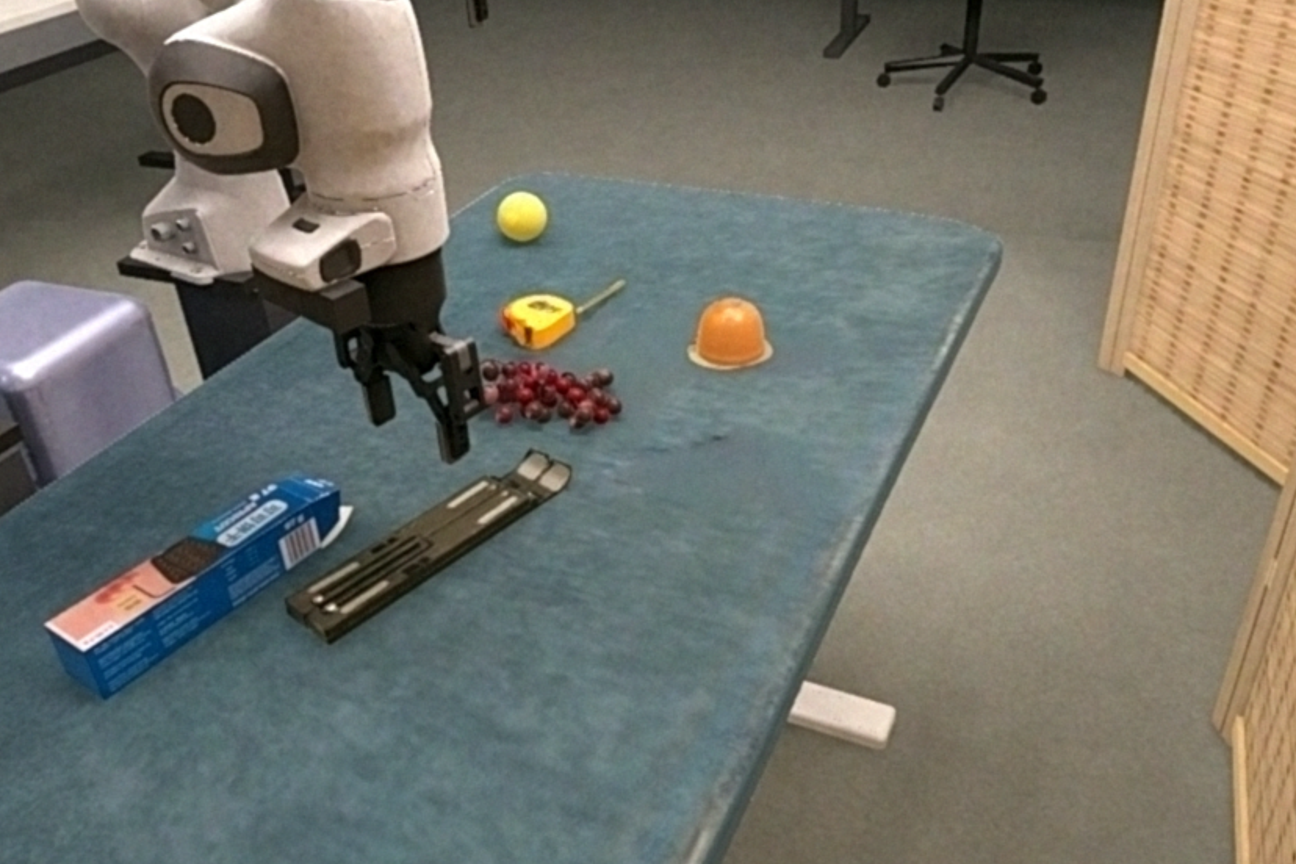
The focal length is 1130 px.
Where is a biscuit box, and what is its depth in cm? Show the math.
Position in the image: (127, 640)
Edge pixels: (177, 542), (225, 615)
Size in the image = √((225 - 177)² + (615 - 542)²) = 87 px
Actual size ≈ 6.7 cm
Depth = focal length · actual size / size in the image = 1130 · 6.7 / 87 = 87.0 cm
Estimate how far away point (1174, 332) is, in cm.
228.8
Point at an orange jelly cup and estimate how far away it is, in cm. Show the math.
Position in the image: (736, 331)
Edge pixels: (687, 349), (762, 324)
Size in the image = √((762 - 687)² + (349 - 324)²) = 79 px
Actual size ≈ 8.6 cm
Depth = focal length · actual size / size in the image = 1130 · 8.6 / 79 = 123.0 cm
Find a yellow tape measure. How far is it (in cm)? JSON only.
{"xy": [526, 324], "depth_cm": 119.9}
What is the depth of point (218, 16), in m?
0.701
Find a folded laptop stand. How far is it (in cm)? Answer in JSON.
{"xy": [515, 492], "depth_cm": 95.5}
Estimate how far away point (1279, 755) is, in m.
1.330
